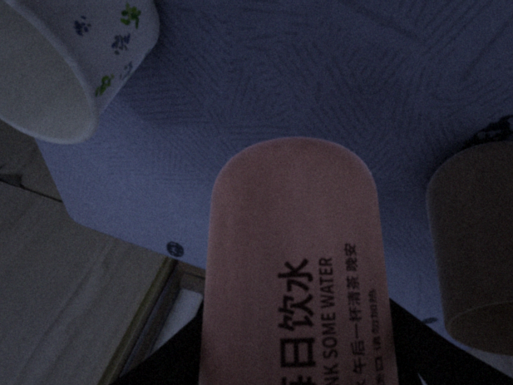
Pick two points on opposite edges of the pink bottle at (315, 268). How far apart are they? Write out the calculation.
True span ≈ 5.3 cm
Opposite edges: (206, 268), (385, 268)
Apparent span = 385 − 206 = 179 px
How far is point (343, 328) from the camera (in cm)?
7.0
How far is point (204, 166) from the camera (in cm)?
25.7
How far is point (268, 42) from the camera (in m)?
0.168
